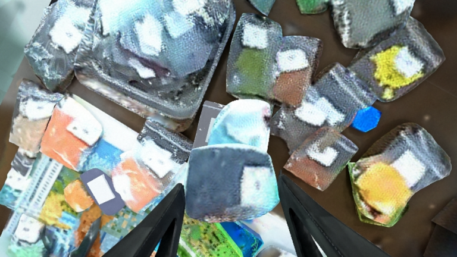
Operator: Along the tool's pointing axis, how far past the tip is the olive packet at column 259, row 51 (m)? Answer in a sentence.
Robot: The axial distance from the jaws to the olive packet at column 259, row 51 is 0.092 metres.
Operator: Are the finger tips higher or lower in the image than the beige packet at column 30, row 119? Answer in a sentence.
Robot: The finger tips are lower in the image.
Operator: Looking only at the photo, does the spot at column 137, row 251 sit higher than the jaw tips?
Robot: No.
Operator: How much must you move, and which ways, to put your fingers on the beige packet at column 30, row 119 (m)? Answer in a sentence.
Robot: The displacement from the fingertips to the beige packet at column 30, row 119 in the end-effector frame is 0.207 metres to the left, 0.019 metres up and 0.068 metres forward.
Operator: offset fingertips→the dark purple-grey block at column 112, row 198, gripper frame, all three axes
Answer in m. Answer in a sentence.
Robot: The gripper-frame move from the fingertips to the dark purple-grey block at column 112, row 198 is 0.128 metres to the left, 0.059 metres down and 0.029 metres forward.
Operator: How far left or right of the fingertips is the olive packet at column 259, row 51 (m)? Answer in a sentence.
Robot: For the fingers to line up with the olive packet at column 259, row 51, the hand should shift 0.031 metres to the right.
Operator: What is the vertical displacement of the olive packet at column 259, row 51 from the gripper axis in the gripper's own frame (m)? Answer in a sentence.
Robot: Relative to where the jaws point in the wrist view, the olive packet at column 259, row 51 is 0.080 metres up.
